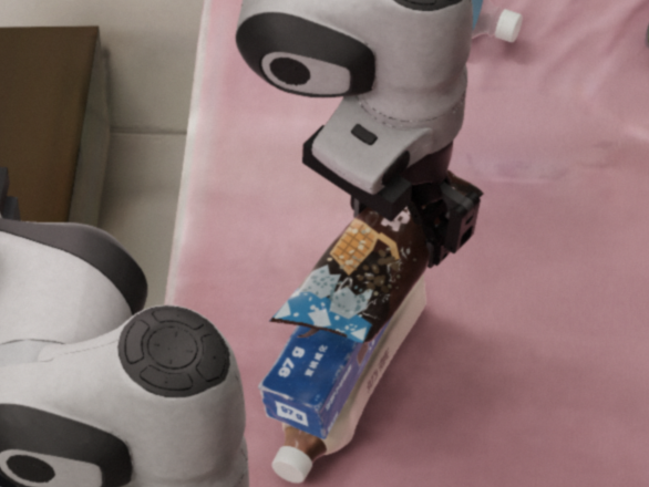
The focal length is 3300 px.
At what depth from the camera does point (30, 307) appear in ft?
7.056

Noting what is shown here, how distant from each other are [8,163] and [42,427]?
1.563m

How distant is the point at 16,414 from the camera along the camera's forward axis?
2109mm

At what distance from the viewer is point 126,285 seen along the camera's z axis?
2.185m

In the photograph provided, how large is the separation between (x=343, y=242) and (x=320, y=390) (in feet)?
0.403

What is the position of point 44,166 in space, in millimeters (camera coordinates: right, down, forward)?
(-308, -85, 3645)

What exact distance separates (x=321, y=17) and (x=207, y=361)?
47.7cm

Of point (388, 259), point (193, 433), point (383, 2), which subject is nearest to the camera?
point (193, 433)

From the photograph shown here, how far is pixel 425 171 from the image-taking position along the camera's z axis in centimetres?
262.8

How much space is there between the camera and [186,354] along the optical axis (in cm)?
209.1

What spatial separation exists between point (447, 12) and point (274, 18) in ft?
0.436

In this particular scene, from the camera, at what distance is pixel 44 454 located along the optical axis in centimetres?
210.9

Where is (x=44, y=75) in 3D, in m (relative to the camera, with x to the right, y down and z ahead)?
(-0.314, -0.189, 3.719)

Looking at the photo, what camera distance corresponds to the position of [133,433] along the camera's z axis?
6.910 ft

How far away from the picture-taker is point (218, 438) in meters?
2.117

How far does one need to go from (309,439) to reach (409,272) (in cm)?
17.9

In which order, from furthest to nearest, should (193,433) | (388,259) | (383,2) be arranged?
(388,259), (383,2), (193,433)

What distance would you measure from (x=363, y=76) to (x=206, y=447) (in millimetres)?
488

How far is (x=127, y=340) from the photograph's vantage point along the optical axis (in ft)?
6.862

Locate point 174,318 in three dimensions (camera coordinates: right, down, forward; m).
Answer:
(-0.096, 0.048, 2.105)

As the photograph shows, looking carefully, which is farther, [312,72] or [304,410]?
[304,410]

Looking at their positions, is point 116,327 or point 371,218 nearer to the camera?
point 116,327

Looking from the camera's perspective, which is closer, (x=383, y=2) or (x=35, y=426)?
(x=35, y=426)
